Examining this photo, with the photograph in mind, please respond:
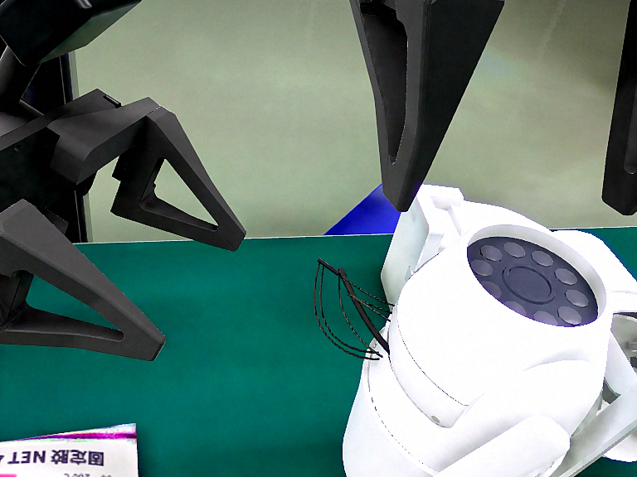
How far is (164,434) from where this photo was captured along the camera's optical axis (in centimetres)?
37.1

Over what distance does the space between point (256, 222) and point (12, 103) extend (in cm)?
144.0

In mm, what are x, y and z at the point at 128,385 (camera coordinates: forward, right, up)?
(392, -121, -94)

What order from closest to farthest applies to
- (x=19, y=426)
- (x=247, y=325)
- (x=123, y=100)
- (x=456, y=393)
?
(x=456, y=393) → (x=19, y=426) → (x=247, y=325) → (x=123, y=100)

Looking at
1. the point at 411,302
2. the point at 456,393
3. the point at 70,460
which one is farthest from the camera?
the point at 70,460

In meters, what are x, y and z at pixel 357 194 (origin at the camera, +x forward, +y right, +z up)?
(1.883, 0.118, 0.136)

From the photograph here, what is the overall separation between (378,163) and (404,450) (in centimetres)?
181.1

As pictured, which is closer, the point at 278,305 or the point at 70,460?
the point at 70,460

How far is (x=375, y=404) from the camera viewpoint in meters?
0.275

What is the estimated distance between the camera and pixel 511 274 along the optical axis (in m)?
0.244

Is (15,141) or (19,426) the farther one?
(19,426)

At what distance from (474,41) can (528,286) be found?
0.399 feet

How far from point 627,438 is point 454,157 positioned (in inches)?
71.11

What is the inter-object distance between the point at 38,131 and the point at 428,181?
5.927ft

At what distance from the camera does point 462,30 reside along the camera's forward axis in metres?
0.145

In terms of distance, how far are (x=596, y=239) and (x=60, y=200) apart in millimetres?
736

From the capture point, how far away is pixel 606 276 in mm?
398

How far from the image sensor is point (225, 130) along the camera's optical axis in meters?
2.022

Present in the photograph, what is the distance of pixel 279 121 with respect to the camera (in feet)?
6.963

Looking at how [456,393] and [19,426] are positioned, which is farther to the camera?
[19,426]

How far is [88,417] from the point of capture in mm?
371

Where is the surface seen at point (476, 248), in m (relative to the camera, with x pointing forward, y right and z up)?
(0.252, 0.065, -0.004)

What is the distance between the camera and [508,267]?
0.805 feet
